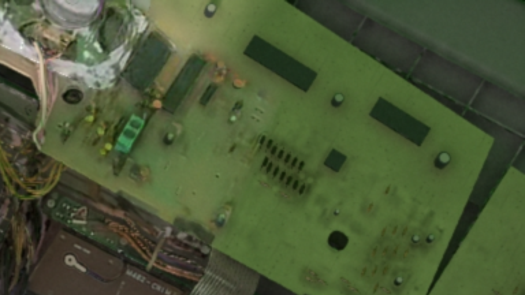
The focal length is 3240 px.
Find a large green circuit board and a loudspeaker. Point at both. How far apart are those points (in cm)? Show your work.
Large green circuit board: at (332, 141), depth ≈ 232.4 cm
Loudspeaker: at (84, 55), depth ≈ 230.4 cm
Gap across the image ≈ 18.8 cm
Depth gap = 232.4 − 230.4 = 2.0 cm
Distance = √(gap across the image² + depth gap²) = √(18.8² + 2.0²) = 18.9 cm
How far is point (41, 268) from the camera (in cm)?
235.1
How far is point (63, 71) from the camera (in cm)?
230.8
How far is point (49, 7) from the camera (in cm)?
228.6
